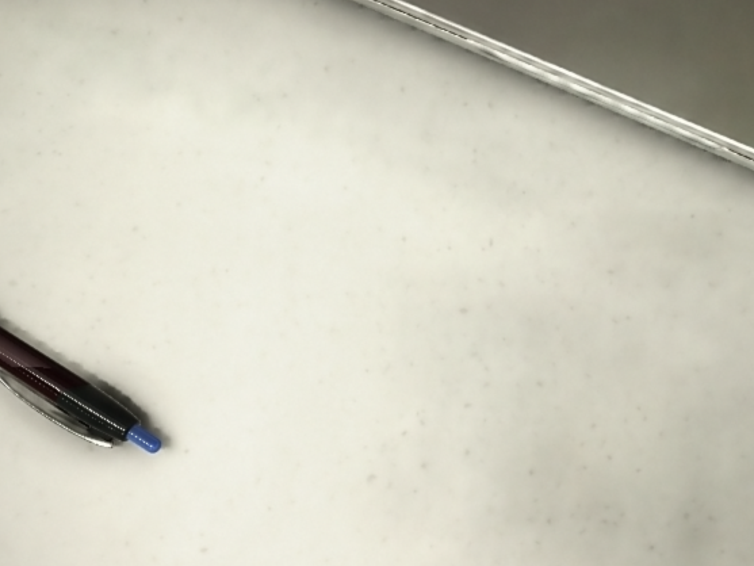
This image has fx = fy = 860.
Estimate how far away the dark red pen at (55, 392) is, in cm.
25.3
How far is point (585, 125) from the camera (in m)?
0.298
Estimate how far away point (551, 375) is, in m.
0.277
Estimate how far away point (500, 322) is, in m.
0.281
